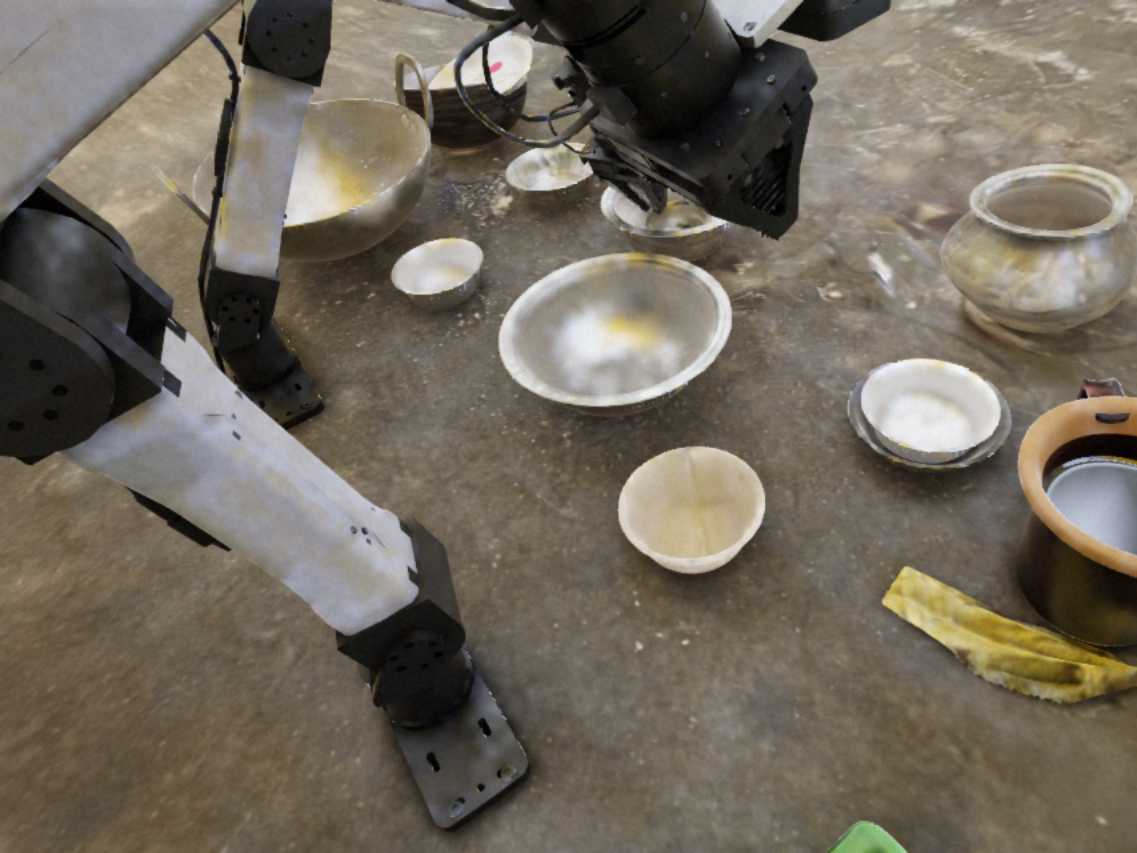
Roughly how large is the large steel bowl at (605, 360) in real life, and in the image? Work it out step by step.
Real size ≈ 21.8 cm
Opposite edges: (499, 335), (728, 335)
Size in pixels = 728 - 499 = 229 px
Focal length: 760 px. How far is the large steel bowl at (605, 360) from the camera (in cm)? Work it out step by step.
Distance = focal length · real size / size in pixels = 760 · 21.8 / 229 = 72.3 cm
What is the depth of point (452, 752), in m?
0.523
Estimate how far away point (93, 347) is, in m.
0.273
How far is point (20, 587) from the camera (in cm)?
69.3
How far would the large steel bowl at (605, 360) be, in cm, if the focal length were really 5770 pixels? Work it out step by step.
Distance = focal length · real size / size in pixels = 5770 · 21.8 / 229 = 549.3 cm
